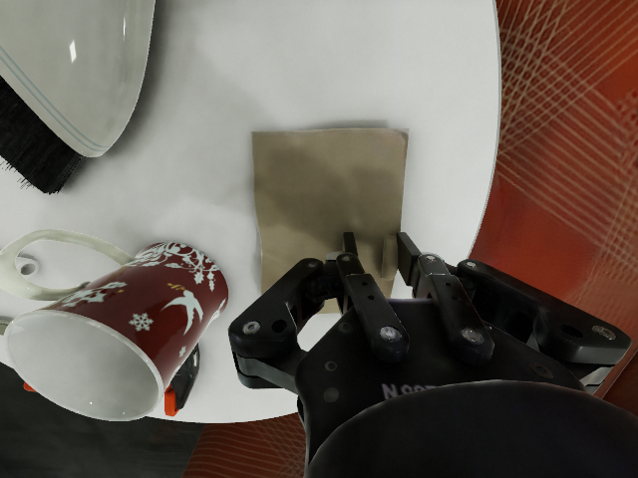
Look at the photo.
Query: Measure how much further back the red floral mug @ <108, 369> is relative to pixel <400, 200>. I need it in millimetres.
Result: 24 mm
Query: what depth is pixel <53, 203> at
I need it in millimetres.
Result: 202 mm
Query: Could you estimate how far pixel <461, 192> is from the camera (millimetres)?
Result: 172 mm
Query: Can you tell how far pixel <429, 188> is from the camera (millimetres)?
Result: 173 mm
